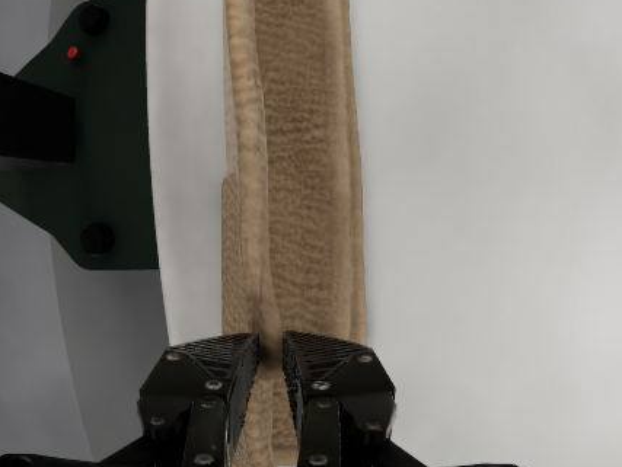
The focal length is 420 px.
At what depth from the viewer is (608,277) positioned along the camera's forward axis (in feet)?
0.824

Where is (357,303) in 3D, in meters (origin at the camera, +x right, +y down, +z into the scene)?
(0.030, 0.044, 0.262)

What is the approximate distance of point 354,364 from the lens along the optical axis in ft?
0.419

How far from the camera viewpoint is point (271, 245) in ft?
0.835

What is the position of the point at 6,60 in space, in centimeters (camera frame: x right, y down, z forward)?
(-106.2, -58.6, 109.2)

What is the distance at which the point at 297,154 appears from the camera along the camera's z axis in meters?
0.249

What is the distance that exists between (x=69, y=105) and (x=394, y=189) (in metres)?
0.764

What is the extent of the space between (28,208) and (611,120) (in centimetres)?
101.4

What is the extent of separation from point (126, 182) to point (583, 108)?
760 mm

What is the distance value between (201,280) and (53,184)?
0.706 m

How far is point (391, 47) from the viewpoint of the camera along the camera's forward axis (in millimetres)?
251

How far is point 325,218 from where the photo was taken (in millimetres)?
253

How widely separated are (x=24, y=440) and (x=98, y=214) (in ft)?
3.844

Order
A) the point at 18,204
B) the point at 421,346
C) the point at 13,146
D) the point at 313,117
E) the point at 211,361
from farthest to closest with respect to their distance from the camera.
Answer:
the point at 18,204 > the point at 13,146 > the point at 421,346 > the point at 313,117 > the point at 211,361

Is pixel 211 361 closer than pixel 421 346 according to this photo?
Yes

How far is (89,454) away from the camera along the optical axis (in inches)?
46.66

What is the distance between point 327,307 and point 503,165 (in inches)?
5.75

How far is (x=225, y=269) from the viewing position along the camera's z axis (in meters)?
0.242

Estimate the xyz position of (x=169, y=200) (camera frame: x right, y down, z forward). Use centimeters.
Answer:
(-9.6, -2.2, 27.3)

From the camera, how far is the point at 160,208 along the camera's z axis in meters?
0.274

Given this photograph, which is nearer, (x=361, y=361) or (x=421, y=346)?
(x=361, y=361)

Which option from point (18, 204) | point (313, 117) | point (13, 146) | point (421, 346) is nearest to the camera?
point (313, 117)

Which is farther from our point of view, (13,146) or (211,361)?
(13,146)
